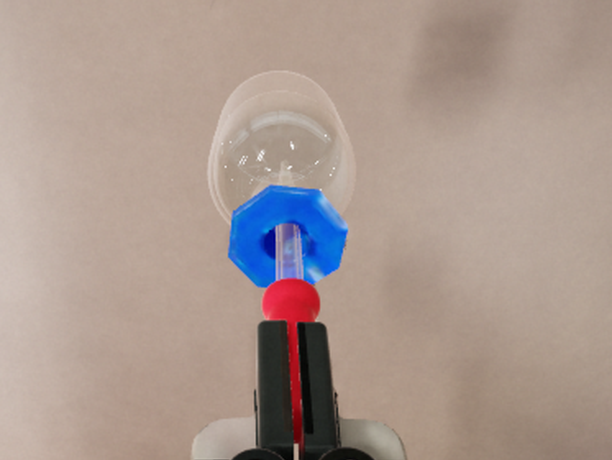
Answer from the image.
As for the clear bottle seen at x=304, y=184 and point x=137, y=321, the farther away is point x=137, y=321.
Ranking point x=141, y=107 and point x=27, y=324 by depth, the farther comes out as point x=27, y=324.
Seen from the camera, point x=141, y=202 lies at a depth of 272 mm.
